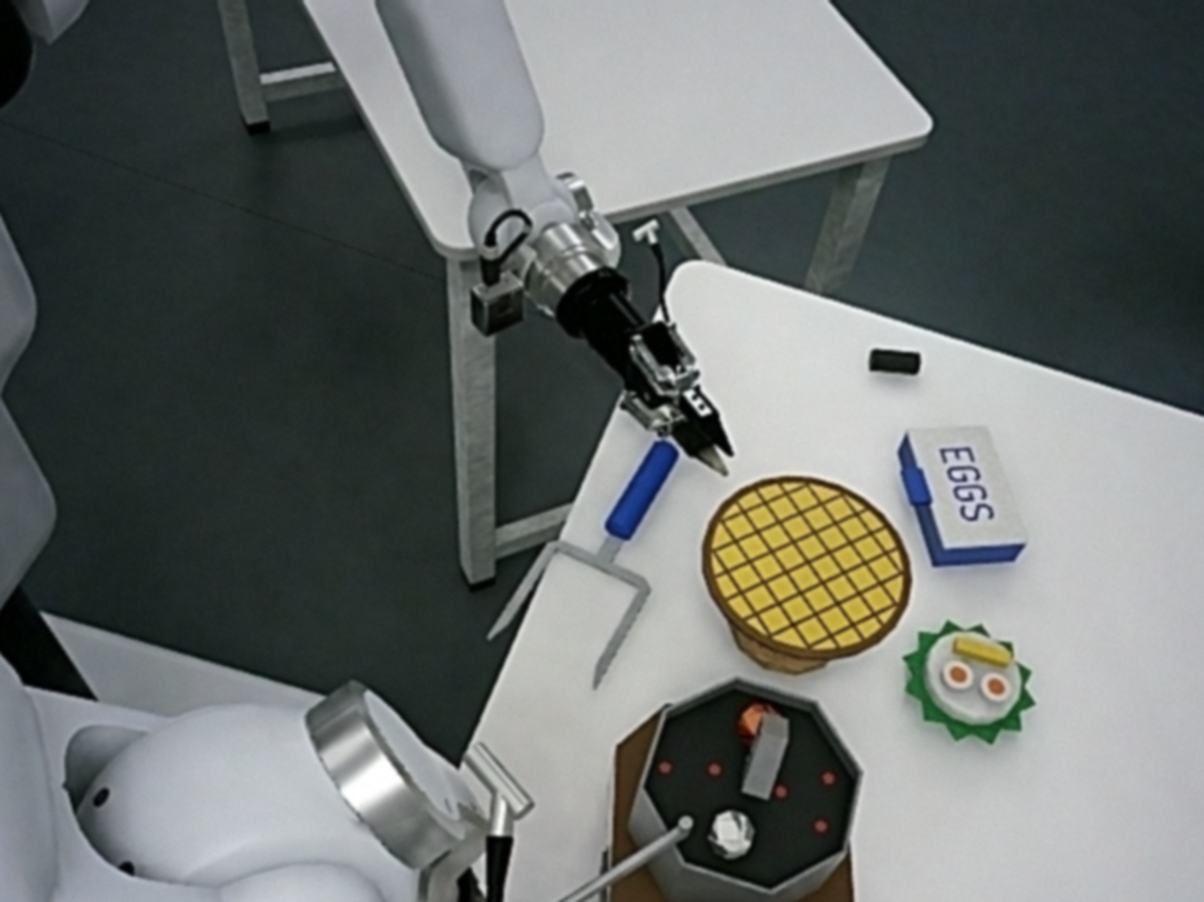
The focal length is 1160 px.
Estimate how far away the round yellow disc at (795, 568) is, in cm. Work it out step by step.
Real span ~ 16.0 cm
Edges: (702, 568), (910, 568)
Span in the image = 910 - 702 = 208 px
Distance from the camera = focal length * real span / span in the image = 1160 * 16.0 / 208 = 89.2 cm
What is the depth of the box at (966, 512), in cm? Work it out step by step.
Real span ~ 13.0 cm
Edges: (936, 427), (984, 563)
Span in the image = sqrt((984 - 936)**2 + (563 - 427)**2) = 144 px
Distance from the camera = focal length * real span / span in the image = 1160 * 13.0 / 144 = 104.7 cm
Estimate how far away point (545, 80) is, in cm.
127.1
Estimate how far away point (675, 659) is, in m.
0.913
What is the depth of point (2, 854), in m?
0.244
